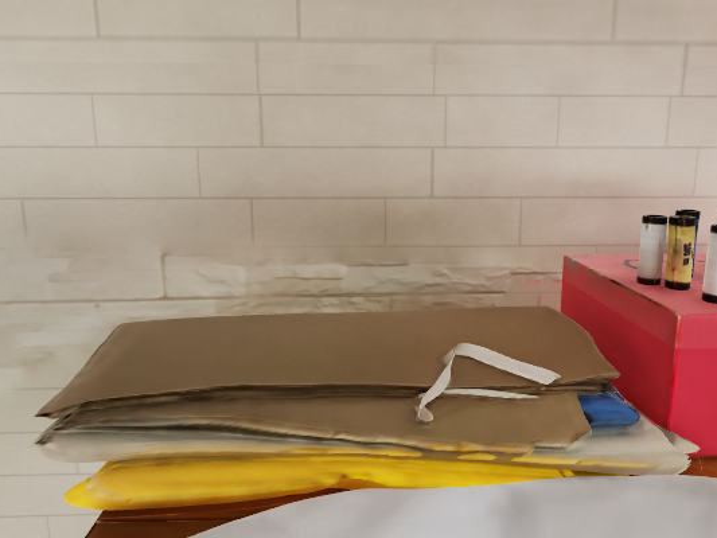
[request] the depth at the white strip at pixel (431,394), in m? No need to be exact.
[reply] about 0.39 m
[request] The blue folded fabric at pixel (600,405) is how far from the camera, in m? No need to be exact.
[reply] about 0.40 m
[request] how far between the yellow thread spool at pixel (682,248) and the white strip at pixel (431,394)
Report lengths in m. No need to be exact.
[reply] about 0.23 m
